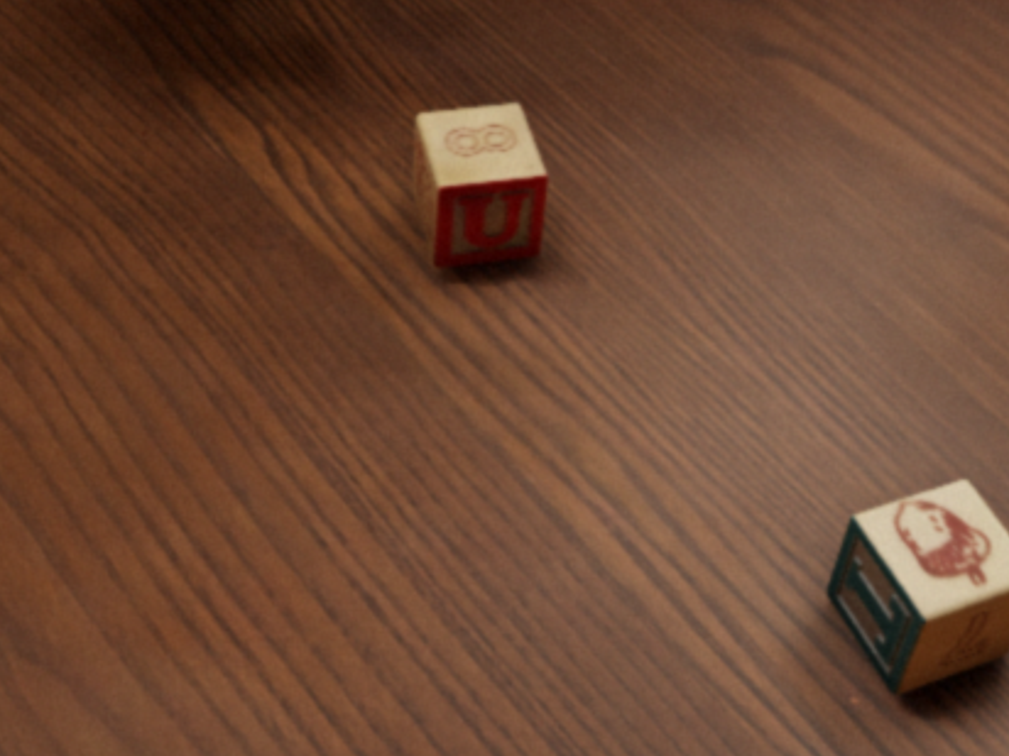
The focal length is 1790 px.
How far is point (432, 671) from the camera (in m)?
0.389
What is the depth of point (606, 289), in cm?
48.0
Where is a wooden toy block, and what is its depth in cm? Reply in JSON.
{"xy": [924, 590], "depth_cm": 37.6}
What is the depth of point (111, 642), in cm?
39.0
